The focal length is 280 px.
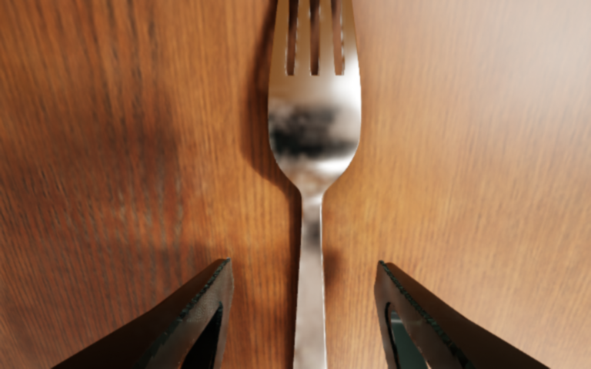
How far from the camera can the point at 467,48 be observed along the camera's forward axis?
8.8 cm

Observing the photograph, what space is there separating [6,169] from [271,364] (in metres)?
0.136

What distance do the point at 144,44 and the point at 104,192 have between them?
5.7cm

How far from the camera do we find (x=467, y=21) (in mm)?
86

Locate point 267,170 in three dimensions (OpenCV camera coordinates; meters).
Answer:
(-0.010, -0.005, 0.103)

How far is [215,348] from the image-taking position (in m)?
0.079

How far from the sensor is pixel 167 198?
0.108 m

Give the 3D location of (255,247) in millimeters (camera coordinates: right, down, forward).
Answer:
(-16, 25, 113)

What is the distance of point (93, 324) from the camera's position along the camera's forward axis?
0.129 m

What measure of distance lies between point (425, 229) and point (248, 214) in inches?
2.69

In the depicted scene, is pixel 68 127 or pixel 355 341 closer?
pixel 68 127

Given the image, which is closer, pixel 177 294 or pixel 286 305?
pixel 177 294

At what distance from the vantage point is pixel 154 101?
9.6cm

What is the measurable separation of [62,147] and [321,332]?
12.2 centimetres

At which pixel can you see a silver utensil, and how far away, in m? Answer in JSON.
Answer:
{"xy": [331, 111], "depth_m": 0.079}

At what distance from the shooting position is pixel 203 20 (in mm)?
88

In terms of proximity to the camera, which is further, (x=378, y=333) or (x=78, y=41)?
(x=378, y=333)

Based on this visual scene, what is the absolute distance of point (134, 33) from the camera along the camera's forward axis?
0.294 ft
